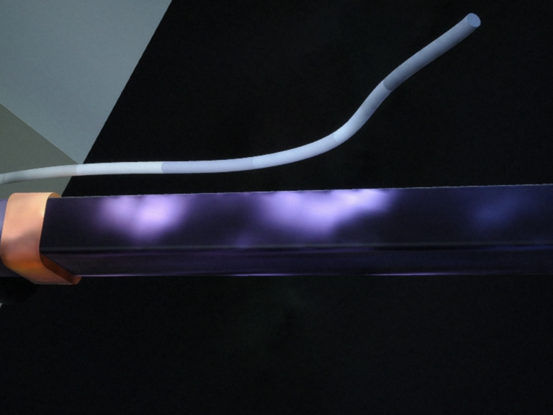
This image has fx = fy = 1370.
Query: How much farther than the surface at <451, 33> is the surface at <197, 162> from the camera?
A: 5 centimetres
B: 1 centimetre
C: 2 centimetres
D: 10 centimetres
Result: D
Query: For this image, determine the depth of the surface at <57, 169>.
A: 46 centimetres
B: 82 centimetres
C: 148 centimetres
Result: A
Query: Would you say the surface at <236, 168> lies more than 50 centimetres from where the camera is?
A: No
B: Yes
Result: A
